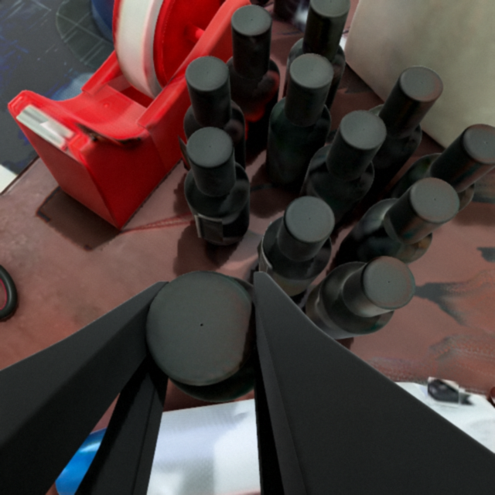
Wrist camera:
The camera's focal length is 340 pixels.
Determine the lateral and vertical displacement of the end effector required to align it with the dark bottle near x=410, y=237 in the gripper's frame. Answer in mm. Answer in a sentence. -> The in-plane displacement from the gripper axis to the dark bottle near x=410, y=237 amounts to 83 millimeters right and 22 millimeters down.
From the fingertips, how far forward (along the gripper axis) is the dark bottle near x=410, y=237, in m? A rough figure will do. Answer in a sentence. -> In the gripper's forward direction, the gap from the tips to the dark bottle near x=410, y=237 measures 0.07 meters.
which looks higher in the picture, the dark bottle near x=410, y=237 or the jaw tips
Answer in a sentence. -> The dark bottle near x=410, y=237 is higher in the picture.
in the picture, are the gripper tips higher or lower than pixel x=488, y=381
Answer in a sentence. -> In the picture, the gripper tips appear higher than pixel x=488, y=381.
